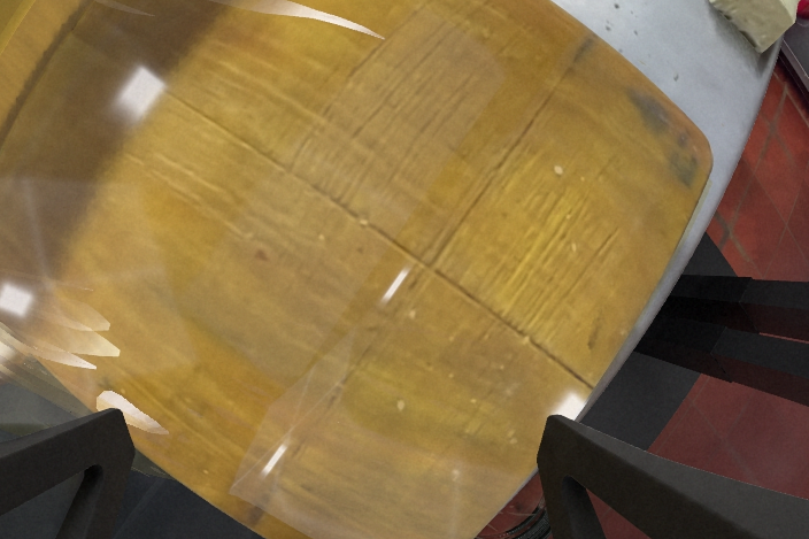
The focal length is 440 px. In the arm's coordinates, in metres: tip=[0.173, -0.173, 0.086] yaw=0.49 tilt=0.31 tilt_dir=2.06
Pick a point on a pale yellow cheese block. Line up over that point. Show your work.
Pale yellow cheese block: at (745, 1)
Going straight down, the gripper lands at: (348, 347)
Gap right in the image ~ 0.307 m
Gap up in the image ~ 0.258 m
Image right, in the arm's axes = (cos(yaw), sin(yaw)) = (cos(0.49), sin(0.49)) = (0.882, 0.471)
Image up, in the arm's axes = (-sin(yaw), cos(yaw)) = (-0.471, 0.882)
Move = gap right * image right + gap up * image up = 0.307 * (0.882, 0.471) + 0.258 * (-0.471, 0.882) = (0.149, 0.372) m
Target = tip + move = (0.173, -0.173) + (0.149, 0.372) = (0.322, 0.199) m
Distance to move = sqrt(0.149**2 + 0.372**2) = 0.401 m
Lined up to begin with (within 0.02 m)? 0.401 >= 0.02, so no
